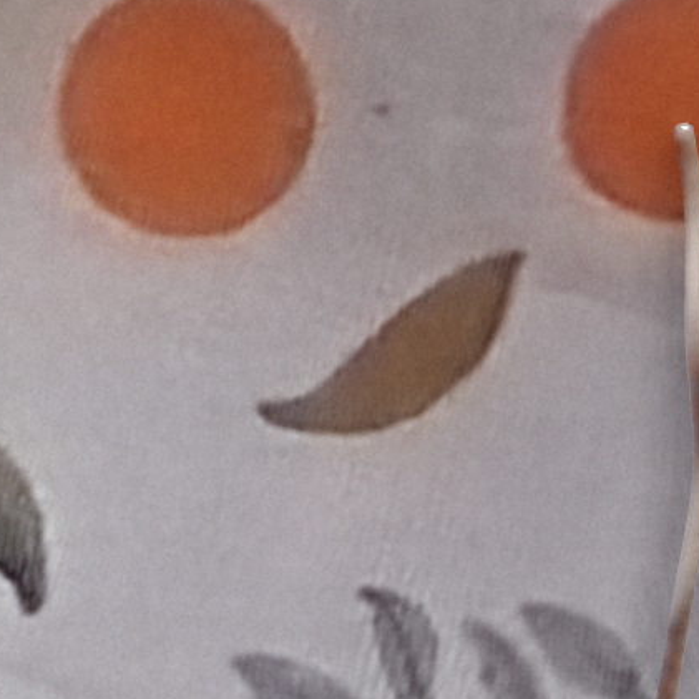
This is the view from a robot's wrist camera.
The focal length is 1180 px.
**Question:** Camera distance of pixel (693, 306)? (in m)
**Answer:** 0.099 meters.

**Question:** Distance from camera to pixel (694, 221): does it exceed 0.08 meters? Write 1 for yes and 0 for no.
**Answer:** 1

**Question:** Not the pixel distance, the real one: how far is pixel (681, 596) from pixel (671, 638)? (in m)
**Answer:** 0.004 meters.

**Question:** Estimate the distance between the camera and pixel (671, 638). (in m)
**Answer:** 0.102 meters.

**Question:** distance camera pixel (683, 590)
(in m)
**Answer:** 0.101 meters.

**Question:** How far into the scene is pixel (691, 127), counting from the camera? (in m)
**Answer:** 0.098 meters.

